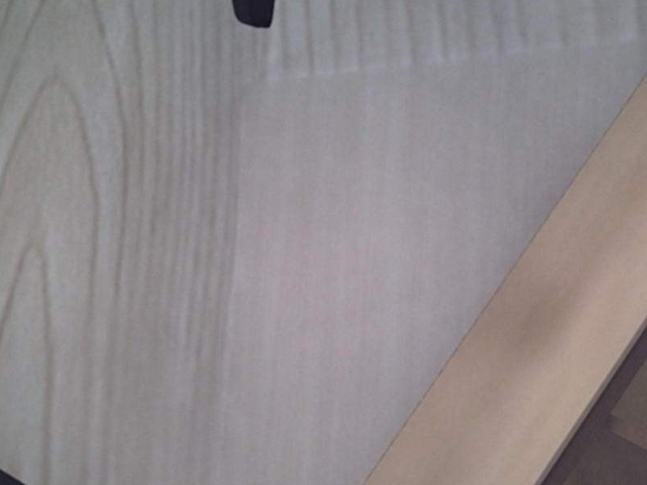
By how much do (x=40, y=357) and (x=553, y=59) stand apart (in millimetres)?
118

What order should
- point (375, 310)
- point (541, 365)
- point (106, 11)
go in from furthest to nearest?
point (106, 11) → point (375, 310) → point (541, 365)

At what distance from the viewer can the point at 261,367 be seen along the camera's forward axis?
58.7 centimetres

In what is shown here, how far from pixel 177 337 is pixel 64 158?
50 millimetres

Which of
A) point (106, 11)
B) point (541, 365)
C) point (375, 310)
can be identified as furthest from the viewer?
point (106, 11)

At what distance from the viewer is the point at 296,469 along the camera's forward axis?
0.574 meters

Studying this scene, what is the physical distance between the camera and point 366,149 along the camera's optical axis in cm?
60.5

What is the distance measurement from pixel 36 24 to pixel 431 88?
8.8 centimetres

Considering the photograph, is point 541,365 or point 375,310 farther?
point 375,310

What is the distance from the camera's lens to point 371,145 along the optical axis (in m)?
0.606

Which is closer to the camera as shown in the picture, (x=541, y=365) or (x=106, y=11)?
(x=541, y=365)

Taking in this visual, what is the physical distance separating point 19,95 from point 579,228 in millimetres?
181

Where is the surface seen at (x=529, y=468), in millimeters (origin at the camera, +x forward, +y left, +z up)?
(466, -32, -35)

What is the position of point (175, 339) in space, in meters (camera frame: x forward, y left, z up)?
(0.594, 0.029, -0.019)

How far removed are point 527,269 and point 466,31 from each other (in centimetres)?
13.9

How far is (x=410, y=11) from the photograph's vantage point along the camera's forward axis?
61.9 cm

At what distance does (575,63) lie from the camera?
23.81 inches

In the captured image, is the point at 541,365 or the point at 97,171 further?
the point at 97,171

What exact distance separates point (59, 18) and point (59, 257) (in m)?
0.058

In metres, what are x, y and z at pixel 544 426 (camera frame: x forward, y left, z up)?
(0.469, -0.034, -0.028)

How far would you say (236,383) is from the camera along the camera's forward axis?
0.586 m

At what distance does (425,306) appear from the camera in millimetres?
585

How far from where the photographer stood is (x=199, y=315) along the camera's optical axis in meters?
0.595
